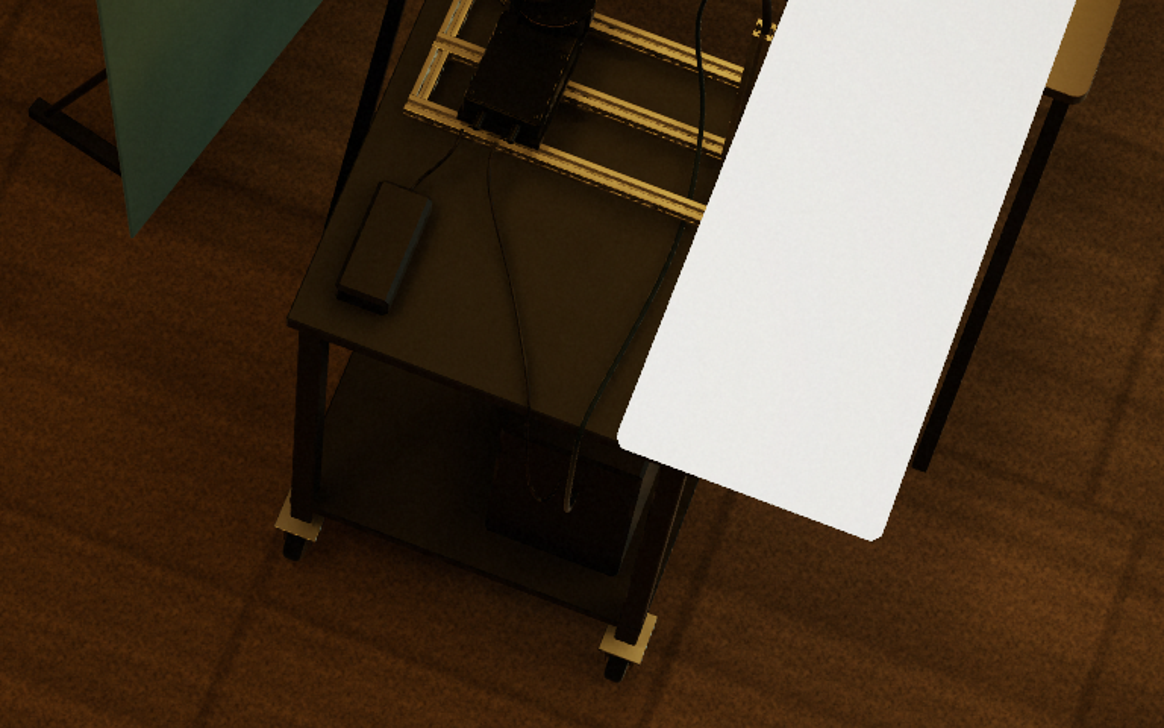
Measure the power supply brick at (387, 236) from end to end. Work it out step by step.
Real span ≈ 14.3 cm
Edges: (358, 306), (408, 188)
Span in pixels = √((408 − 358)² + (306 − 188)²) = 128 px
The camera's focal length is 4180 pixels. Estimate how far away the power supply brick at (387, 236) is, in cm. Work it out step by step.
Distance from the camera = focal length × real span / span in pixels = 4180 × 14.3 / 128 = 467.0 cm
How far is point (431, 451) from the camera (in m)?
5.052
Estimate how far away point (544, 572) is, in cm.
500.5
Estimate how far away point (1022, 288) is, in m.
5.361
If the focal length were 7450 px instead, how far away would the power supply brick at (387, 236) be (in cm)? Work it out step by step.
Distance from the camera = focal length × real span / span in pixels = 7450 × 14.3 / 128 = 832.3 cm
